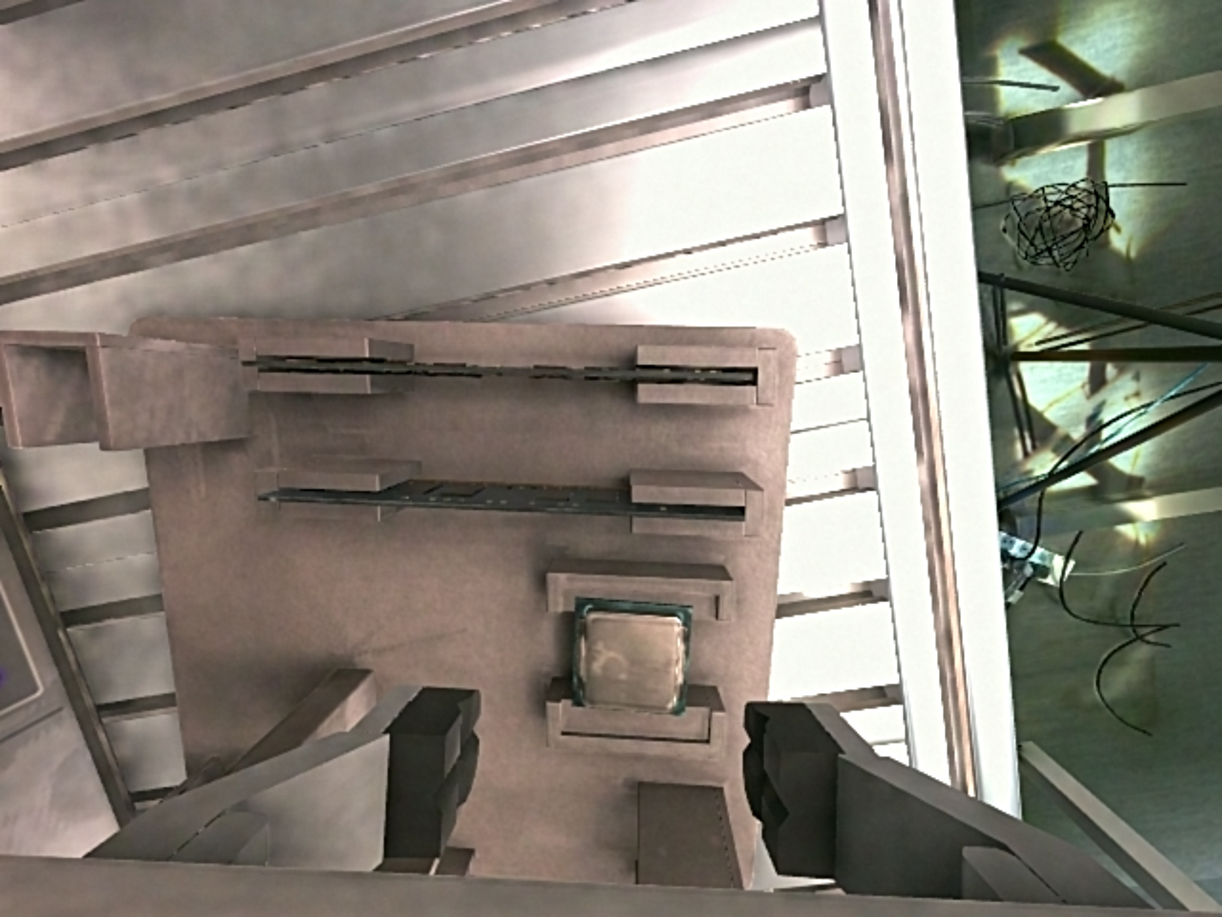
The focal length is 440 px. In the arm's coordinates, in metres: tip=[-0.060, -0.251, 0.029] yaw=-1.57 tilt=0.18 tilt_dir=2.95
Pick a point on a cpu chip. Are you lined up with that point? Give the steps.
Cpu chip: pixel (606, 669)
Spot straight below the gripper: (620, 593)
Offset right in the picture ≈ -0.003 m
Offset up in the picture ≈ -0.023 m
Picture right, in the arm's axes = (cos(yaw), sin(yaw)) = (cos(-1.57), sin(-1.57)) = (0.001, -1.000)
Picture up, in the arm's axes = (-sin(yaw), cos(yaw)) = (1.000, 0.001)
Move = offset right · picture right + offset up · picture up = -0.003 · (0.001, -1.000) + (-0.023) · (1.000, 0.001) = (-0.023, 0.003) m
Goal = tip + move = (-0.060, -0.251) + (-0.023, 0.003) = (-0.083, -0.248) m
Length of the move = √((-0.023)² + 0.003²) = 0.023 m
Lined up (within 0.02 m)? 0.023 ≥ 0.02, so no
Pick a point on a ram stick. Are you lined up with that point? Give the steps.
Ram stick: pixel (505, 503)
Spot straight below the gripper: (620, 593)
Offset right in the picture ≈ -0.032 m
Offset up in the picture ≈ 0.032 m
Picture right, in the arm's axes = (cos(yaw), sin(yaw)) = (cos(-1.57), sin(-1.57)) = (0.001, -1.000)
Picture up, in the arm's axes = (-sin(yaw), cos(yaw)) = (1.000, 0.001)
Move = offset right · picture right + offset up · picture up = -0.032 · (0.001, -1.000) + 0.032 · (1.000, 0.001) = (0.032, 0.032) m
Goal = tip + move = (-0.060, -0.251) + (0.032, 0.032) = (-0.028, -0.219) m
Length of the move = √(0.032² + 0.032²) = 0.045 m
Lined up (within 0.02 m)? 0.045 ≥ 0.02, so no
